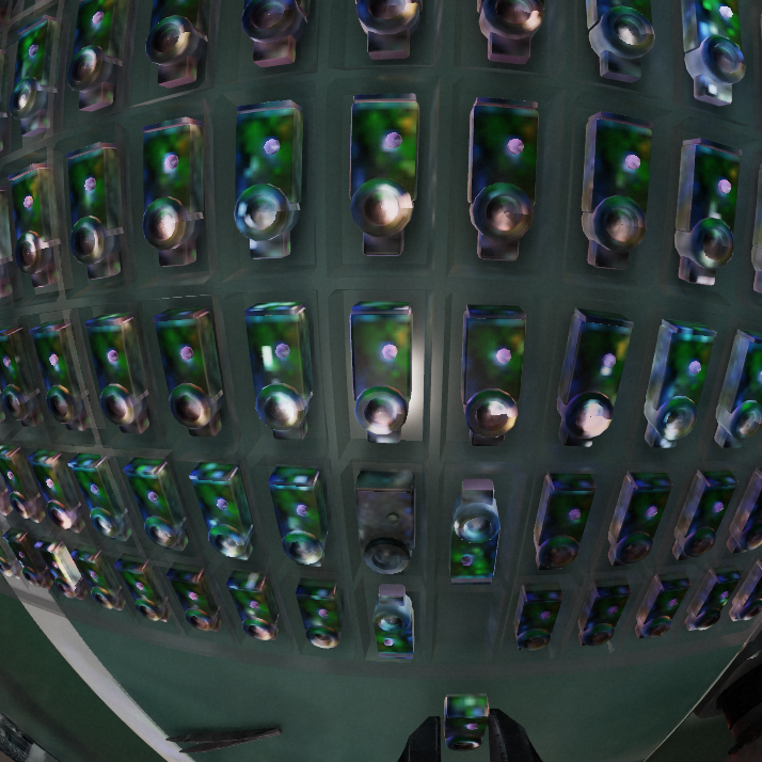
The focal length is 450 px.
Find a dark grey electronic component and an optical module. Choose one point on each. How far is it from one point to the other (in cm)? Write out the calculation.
Dark grey electronic component: pixel (392, 493), depth ~ 10.8 cm
Optical module: pixel (458, 725), depth ~ 11.3 cm
Offset in the image plane ~ 7.5 cm
Depth offset = 11.3 - 10.8 = 0.5 cm
Total distance = sqrt(offset in the image plane**2 + depth offset**2) = sqrt(7.5**2 + 0.5**2) = 7.5 cm
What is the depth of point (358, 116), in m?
0.072
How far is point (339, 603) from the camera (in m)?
0.137
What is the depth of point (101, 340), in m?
0.090
